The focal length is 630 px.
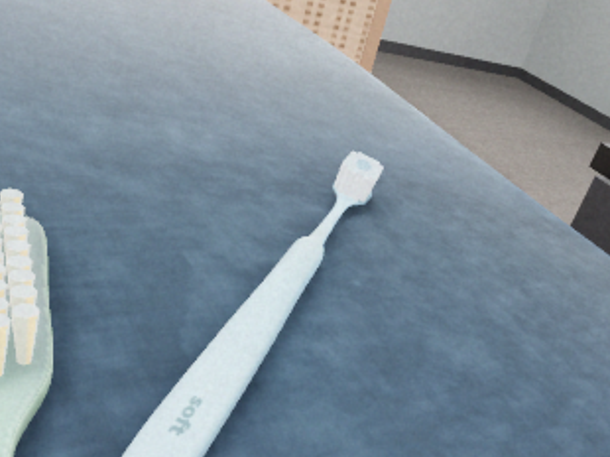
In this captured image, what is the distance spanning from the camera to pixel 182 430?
0.430 feet

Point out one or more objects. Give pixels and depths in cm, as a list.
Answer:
- toothbrush (258, 318): 16.9 cm

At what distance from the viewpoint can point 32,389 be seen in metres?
0.134

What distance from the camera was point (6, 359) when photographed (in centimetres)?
13.9

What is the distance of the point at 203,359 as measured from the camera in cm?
15.1

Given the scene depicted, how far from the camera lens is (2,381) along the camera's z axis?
0.439ft

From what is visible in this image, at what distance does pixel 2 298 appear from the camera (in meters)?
0.135
